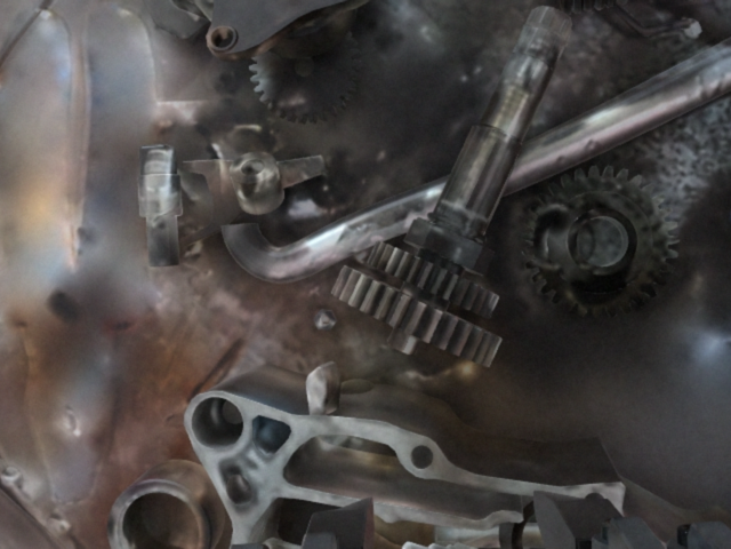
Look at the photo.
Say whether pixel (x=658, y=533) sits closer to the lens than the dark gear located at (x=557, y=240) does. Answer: Yes.
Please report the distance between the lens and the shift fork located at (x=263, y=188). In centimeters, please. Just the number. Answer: 31.2
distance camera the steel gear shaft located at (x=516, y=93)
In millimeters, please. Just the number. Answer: 290
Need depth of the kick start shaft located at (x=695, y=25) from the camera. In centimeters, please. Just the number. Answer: 30.1
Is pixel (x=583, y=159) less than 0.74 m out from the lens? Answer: Yes.
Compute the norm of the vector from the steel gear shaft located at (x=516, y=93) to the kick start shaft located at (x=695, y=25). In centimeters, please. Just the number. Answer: 7.2
